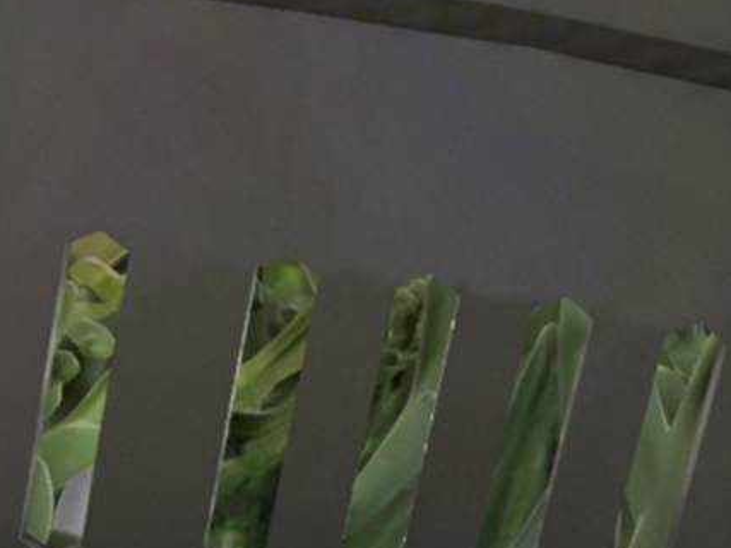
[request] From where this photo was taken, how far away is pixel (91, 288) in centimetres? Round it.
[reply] 58 cm
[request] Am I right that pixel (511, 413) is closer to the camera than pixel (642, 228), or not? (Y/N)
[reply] N
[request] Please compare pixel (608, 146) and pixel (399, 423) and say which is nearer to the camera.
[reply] Pixel (608, 146)
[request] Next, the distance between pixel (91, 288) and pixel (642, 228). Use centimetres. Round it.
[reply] 35 cm
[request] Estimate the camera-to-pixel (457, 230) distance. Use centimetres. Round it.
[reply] 25 cm
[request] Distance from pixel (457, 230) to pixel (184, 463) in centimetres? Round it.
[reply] 4 cm
